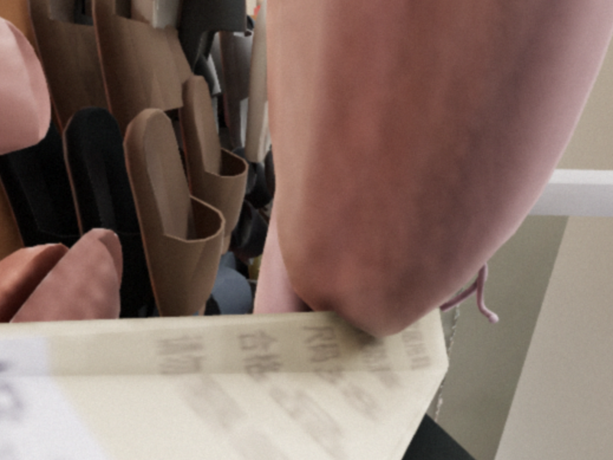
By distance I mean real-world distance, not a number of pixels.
**How far is the spot at [385, 146] located from the spot at [291, 112]? Reply in plain English.**
Somewhere around 2.9 cm.

**Tell me how far into the scene the spot at [326, 330] sits, measured from the camera. Reply in plain English.**
4.8 cm from the camera.

**what is distance between the spot at [100, 306] and the spot at [52, 248]
Reply in plain English.**
Around 4.5 cm.

**How far away from the viewer does the spot at [385, 146] sit? Reply in plain English.**
3.3 cm, roughly.

**Depth reading at the spot at [424, 341]? Reply in plain English.**
Estimated at 5.7 cm.

**Determine whether the spot at [52, 248] is located at a distance greater than 10 cm from the camera.**
yep

**what is distance of the spot at [100, 306] to the camera
Reply in plain English.**
Estimated at 21.2 cm.

**Distance from camera: which is greater, the spot at [291, 112] or the spot at [4, 39]? Reply in plain English.**
The farther one is the spot at [4, 39].

